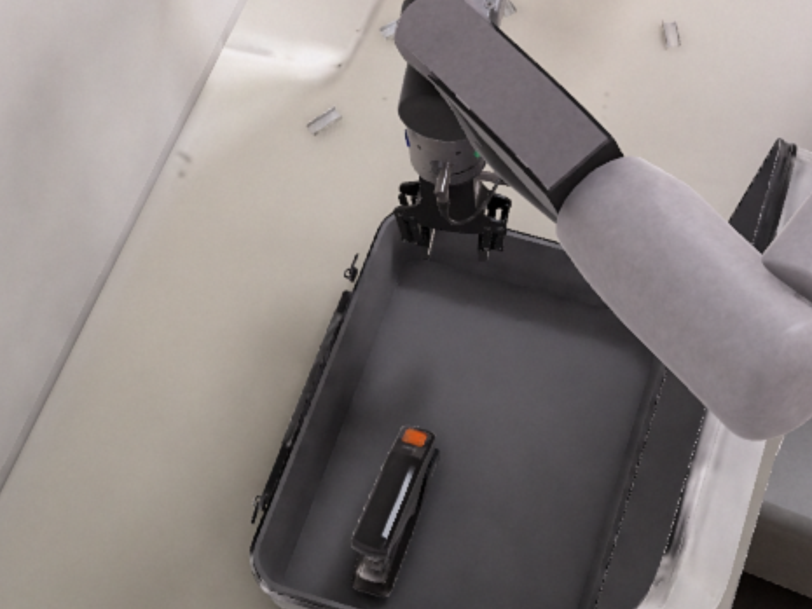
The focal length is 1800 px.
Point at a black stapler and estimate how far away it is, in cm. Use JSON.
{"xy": [388, 496], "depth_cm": 140.3}
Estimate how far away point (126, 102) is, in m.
1.511
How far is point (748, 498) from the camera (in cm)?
114.2
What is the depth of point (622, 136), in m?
1.643
